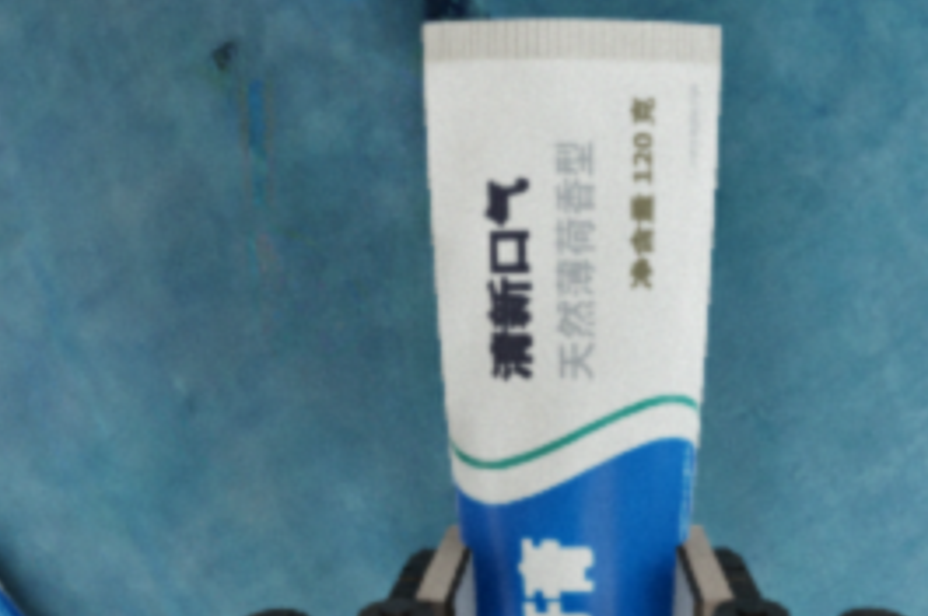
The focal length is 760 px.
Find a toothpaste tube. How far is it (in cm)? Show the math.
Position in the image: (614, 194)
Edges: (445, 381), (703, 381)
Apparent size = 703 - 445 = 258 px
Actual size ~ 4.8 cm
Distance = focal length * actual size / apparent size = 760 * 4.8 / 258 = 14.1 cm
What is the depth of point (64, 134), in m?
0.188
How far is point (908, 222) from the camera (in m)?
0.196
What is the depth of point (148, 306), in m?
0.198
